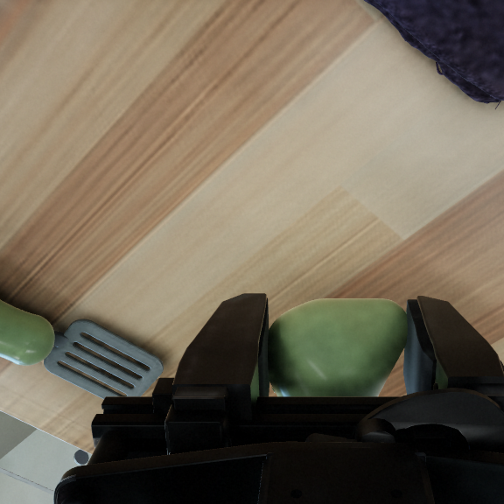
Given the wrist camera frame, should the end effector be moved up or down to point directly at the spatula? Down in the wrist-cam view.
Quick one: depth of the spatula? 8.7 inches or so.
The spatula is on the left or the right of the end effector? Pretty sure it's left.
